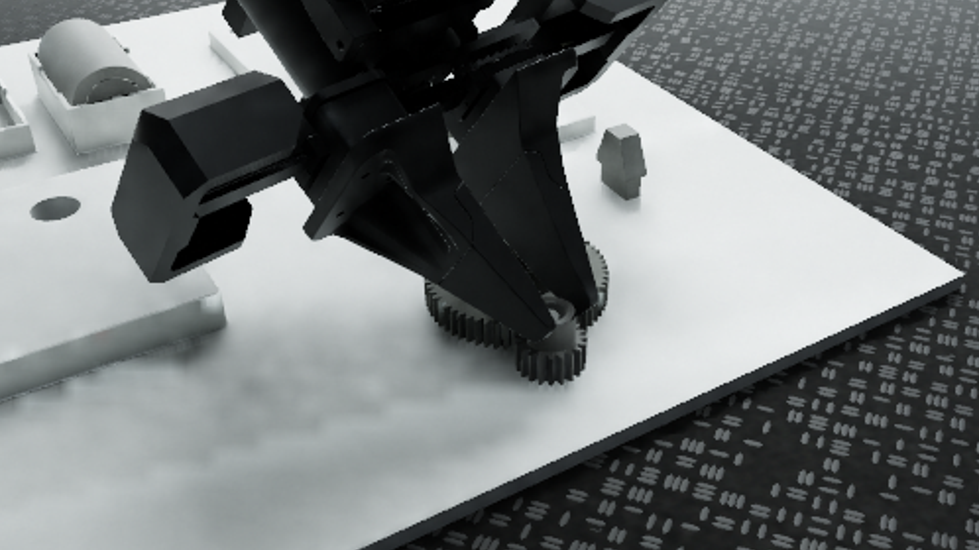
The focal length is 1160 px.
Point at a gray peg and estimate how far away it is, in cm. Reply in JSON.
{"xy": [616, 152], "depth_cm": 44.4}
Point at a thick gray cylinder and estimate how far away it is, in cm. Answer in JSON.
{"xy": [101, 65], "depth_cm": 46.3}
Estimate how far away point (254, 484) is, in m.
0.322
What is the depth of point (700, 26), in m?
0.613
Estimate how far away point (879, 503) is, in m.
0.330
